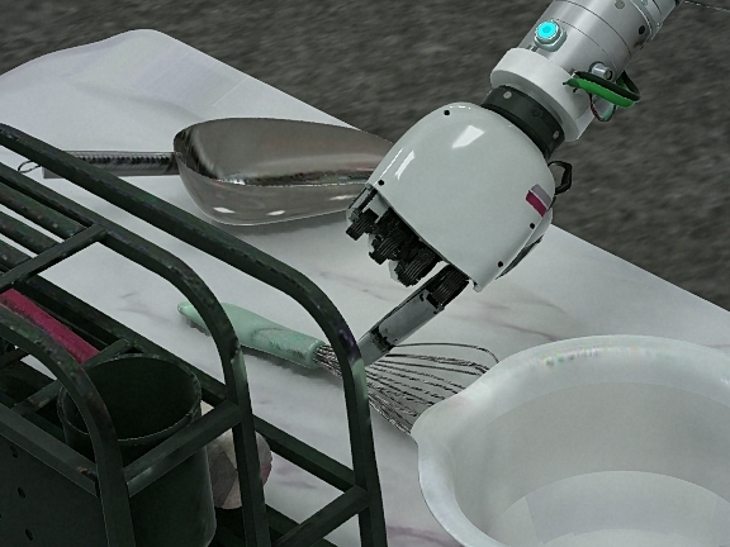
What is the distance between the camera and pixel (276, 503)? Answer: 4.8 ft
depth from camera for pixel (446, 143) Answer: 4.4 ft
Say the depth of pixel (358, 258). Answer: 5.5 ft
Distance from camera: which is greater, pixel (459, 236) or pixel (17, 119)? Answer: Pixel (17, 119)
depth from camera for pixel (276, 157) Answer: 5.8 ft
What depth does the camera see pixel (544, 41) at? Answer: 4.4 ft
